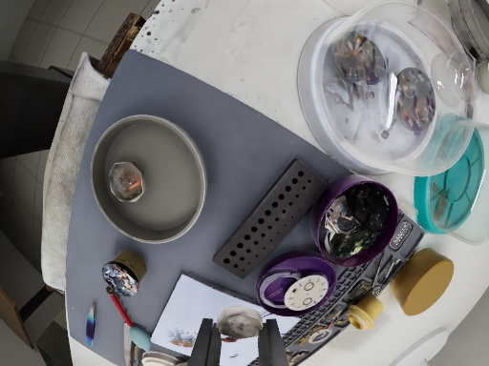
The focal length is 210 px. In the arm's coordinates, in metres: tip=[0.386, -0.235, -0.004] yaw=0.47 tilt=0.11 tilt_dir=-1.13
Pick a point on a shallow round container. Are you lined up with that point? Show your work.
Shallow round container: pixel (169, 149)
Spot straight below the gripper: (241, 270)
Error right in the picture ≈ -0.038 m
Error up in the picture ≈ 0.071 m
Picture right, in the arm's axes = (cos(yaw), sin(yaw)) = (cos(0.47), sin(0.47)) = (0.892, 0.453)
Picture up, in the arm's axes = (-sin(yaw), cos(yaw)) = (-0.453, 0.892)
Move = error right × picture right + error up × picture up = -0.038 × (0.892, 0.453) + 0.071 × (-0.453, 0.892) = (-0.066, 0.046) m
Goal = tip + move = (0.386, -0.235) + (-0.066, 0.046) = (0.320, -0.189) m
Length of the move = √((-0.066)² + 0.046²) = 0.080 m
Lined up (within 0.02 m)? 0.080 ≥ 0.02, so no
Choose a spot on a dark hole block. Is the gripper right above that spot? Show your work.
Dark hole block: pixel (281, 208)
Spot straight below the gripper: (241, 270)
Error right in the picture ≈ 0.020 m
Error up in the picture ≈ 0.040 m
Picture right, in the arm's axes = (cos(yaw), sin(yaw)) = (cos(0.47), sin(0.47)) = (0.892, 0.453)
Picture up, in the arm's axes = (-sin(yaw), cos(yaw)) = (-0.453, 0.892)
Move = error right × picture right + error up × picture up = 0.020 × (0.892, 0.453) + 0.040 × (-0.453, 0.892) = (0.000, 0.045) m
Goal = tip + move = (0.386, -0.235) + (0.000, 0.045) = (0.386, -0.190) m
Length of the move = √(0.000² + 0.045²) = 0.045 m
Lined up (within 0.02 m)? 0.045 ≥ 0.02, so no
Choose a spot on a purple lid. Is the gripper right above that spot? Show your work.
Purple lid: pixel (301, 259)
Spot straight below the gripper: (241, 270)
Error right in the picture ≈ 0.037 m
Error up in the picture ≈ 0.004 m
Picture right, in the arm's axes = (cos(yaw), sin(yaw)) = (cos(0.47), sin(0.47)) = (0.892, 0.453)
Picture up, in the arm's axes = (-sin(yaw), cos(yaw)) = (-0.453, 0.892)
Move = error right × picture right + error up × picture up = 0.037 × (0.892, 0.453) + 0.004 × (-0.453, 0.892) = (0.031, 0.020) m
Goal = tip + move = (0.386, -0.235) + (0.031, 0.020) = (0.417, -0.215) m
Length of the move = √(0.031² + 0.020²) = 0.037 m
Lined up (within 0.02 m)? 0.037 ≥ 0.02, so no
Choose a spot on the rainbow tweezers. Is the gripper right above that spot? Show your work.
Rainbow tweezers: pixel (90, 329)
Spot straight below the gripper: (241, 270)
Error right in the picture ≈ -0.162 m
Error up in the picture ≈ -0.109 m
Picture right, in the arm's axes = (cos(yaw), sin(yaw)) = (cos(0.47), sin(0.47)) = (0.892, 0.453)
Picture up, in the arm's axes = (-sin(yaw), cos(yaw)) = (-0.453, 0.892)
Move = error right × picture right + error up × picture up = -0.162 × (0.892, 0.453) + (-0.109) × (-0.453, 0.892) = (-0.095, -0.171) m
Goal = tip + move = (0.386, -0.235) + (-0.095, -0.171) = (0.291, -0.406) m
Length of the move = √((-0.095)² + (-0.171)²) = 0.196 m
Lined up (within 0.02 m)? 0.196 ≥ 0.02, so no
